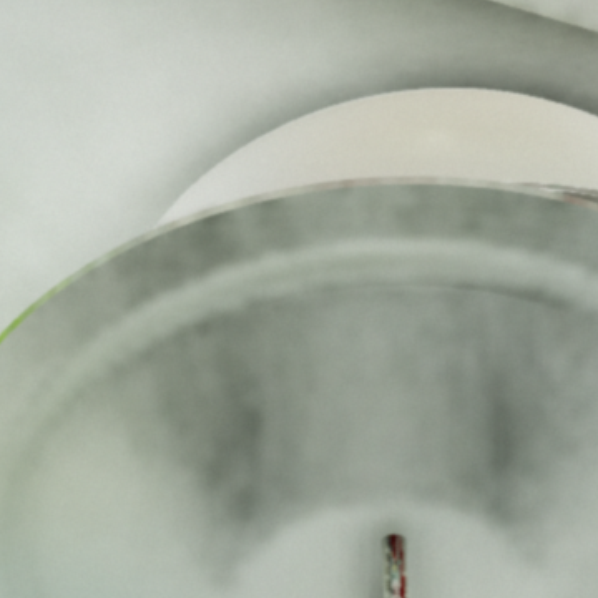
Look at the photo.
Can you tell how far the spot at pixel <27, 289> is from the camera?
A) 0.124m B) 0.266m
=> A
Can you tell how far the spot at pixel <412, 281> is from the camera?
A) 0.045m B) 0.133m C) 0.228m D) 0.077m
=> D
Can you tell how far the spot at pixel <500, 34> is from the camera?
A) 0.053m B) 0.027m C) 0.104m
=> C
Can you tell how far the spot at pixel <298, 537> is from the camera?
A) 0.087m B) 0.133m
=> A
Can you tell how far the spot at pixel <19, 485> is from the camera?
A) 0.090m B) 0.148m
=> A
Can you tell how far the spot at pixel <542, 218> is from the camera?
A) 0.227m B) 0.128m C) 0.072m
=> C
